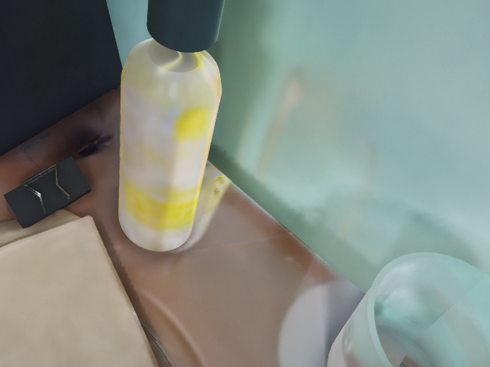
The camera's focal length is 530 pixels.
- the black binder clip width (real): 0.019 meters
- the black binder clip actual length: 0.035 meters
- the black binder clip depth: 0.224 meters
